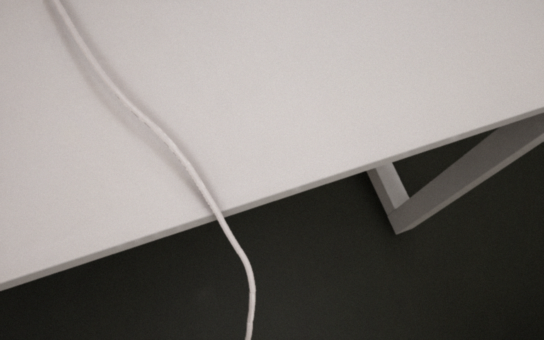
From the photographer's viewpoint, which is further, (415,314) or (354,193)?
(354,193)

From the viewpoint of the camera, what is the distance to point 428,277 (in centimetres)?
133.4

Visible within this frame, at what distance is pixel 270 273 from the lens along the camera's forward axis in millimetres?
1264

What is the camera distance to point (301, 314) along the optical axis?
1.243 metres

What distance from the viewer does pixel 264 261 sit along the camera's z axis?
1.272 m

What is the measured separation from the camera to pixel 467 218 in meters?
1.414

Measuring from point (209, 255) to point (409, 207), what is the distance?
1.500ft

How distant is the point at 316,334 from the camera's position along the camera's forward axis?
1232 millimetres

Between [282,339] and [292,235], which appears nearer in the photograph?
[282,339]

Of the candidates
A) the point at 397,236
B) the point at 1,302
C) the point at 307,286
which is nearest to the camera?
the point at 1,302

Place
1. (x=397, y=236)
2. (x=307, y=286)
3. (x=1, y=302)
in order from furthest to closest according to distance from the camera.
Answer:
(x=397, y=236) > (x=307, y=286) > (x=1, y=302)

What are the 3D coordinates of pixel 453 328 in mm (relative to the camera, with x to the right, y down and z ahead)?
(419, 365, 1299)

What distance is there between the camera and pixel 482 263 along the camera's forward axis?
137.5 centimetres

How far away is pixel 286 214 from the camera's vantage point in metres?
1.325

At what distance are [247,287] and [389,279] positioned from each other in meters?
0.335

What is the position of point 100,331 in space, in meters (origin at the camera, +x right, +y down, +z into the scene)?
(-0.351, 0.330, 1.151)

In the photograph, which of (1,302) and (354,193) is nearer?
(1,302)

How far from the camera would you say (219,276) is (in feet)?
4.066

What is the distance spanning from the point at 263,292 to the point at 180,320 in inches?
7.45

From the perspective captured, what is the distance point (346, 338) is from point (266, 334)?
180 millimetres

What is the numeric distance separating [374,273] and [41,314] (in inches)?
28.67

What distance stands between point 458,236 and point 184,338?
2.308ft

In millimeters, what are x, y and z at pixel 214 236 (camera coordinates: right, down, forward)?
(-129, 150, 1272)
